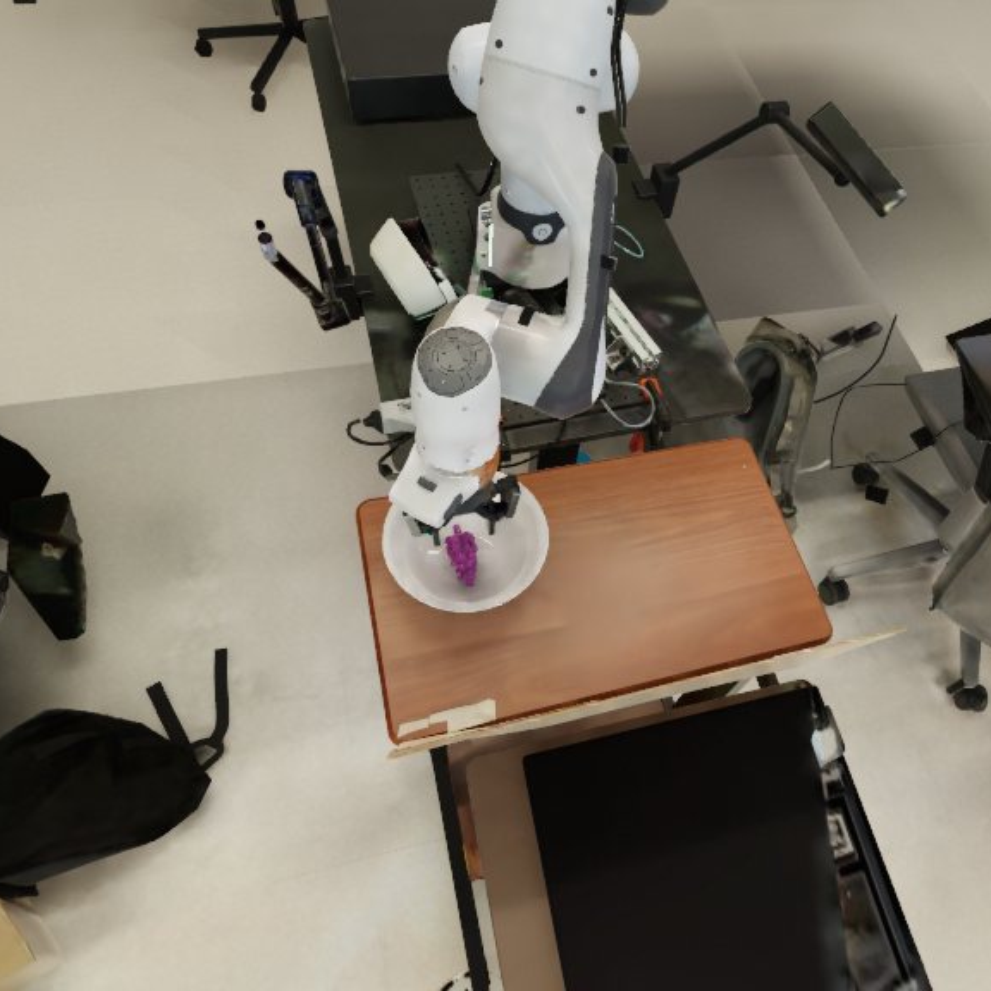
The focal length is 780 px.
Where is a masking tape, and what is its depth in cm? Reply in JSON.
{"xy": [465, 720], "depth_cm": 93.3}
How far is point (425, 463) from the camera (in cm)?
80.5
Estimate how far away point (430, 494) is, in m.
0.80
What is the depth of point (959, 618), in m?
1.58
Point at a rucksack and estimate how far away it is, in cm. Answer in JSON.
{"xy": [19, 800], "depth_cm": 132.3}
